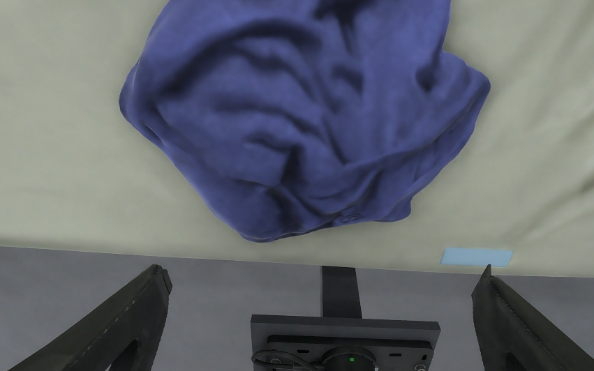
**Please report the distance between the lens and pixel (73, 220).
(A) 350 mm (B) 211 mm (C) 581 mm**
A

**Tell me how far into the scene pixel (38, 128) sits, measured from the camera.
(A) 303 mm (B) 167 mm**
A

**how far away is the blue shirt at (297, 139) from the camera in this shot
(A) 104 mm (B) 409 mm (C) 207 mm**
C

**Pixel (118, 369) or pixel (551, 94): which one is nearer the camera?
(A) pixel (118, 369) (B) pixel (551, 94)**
A

